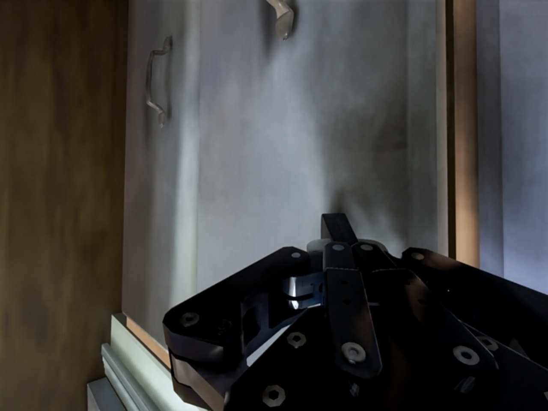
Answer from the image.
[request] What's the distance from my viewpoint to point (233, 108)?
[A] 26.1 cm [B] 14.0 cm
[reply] [A]
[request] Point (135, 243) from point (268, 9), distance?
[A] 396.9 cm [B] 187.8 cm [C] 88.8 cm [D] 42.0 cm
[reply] [D]
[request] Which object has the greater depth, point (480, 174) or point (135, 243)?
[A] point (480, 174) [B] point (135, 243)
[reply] [B]
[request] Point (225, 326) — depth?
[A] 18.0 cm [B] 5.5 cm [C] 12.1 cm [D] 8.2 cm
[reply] [D]
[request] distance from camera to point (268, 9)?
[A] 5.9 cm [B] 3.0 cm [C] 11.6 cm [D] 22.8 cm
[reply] [D]
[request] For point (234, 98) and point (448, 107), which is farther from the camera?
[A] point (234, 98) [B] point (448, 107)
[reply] [B]
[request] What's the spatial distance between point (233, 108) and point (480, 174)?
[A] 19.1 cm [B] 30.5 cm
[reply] [A]
